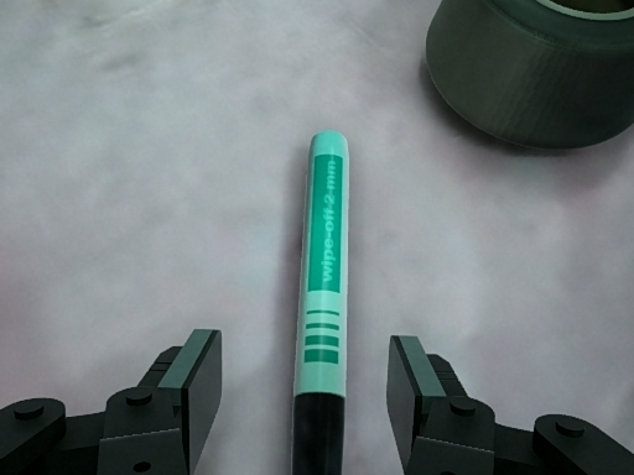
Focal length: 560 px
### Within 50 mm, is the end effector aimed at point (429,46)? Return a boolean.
False

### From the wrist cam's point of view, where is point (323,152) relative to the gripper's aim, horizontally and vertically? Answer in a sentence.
To point right at point (323,152), I need to shift 5 mm right and 54 mm up.

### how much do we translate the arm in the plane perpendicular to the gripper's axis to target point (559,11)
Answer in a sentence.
In the plane perpendicular to the gripper's axis, the tool must move to align with point (559,11) by 88 mm right and 104 mm up.

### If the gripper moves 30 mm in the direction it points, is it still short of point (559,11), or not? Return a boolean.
True

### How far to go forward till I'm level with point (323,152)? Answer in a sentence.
The along-axis distance from the fingertips to point (323,152) works out to 75 mm.

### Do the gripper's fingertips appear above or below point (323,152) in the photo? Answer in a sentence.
In the photo, the gripper's fingertips are below point (323,152).

